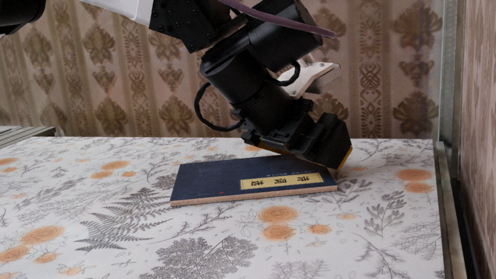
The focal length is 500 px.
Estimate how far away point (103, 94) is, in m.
0.967
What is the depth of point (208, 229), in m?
0.484
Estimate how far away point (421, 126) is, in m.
0.797
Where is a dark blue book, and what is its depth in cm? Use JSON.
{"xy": [239, 178], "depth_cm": 59.3}
